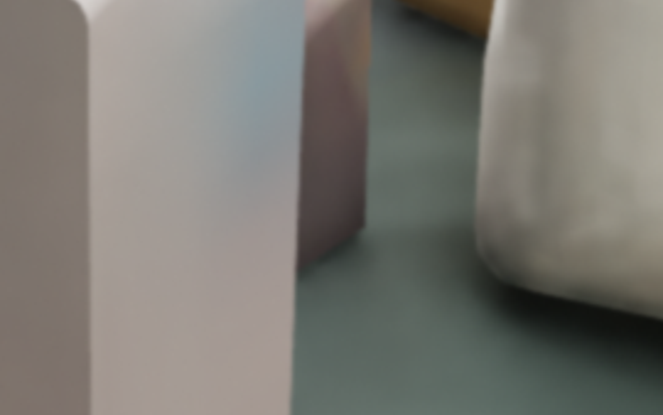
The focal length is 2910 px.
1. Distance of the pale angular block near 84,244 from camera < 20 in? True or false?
true
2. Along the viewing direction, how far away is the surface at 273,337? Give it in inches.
13.6
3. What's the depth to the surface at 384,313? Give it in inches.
15.9
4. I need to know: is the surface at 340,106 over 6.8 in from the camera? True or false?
true
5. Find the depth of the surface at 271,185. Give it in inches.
13.1
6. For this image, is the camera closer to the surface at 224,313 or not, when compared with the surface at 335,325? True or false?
true
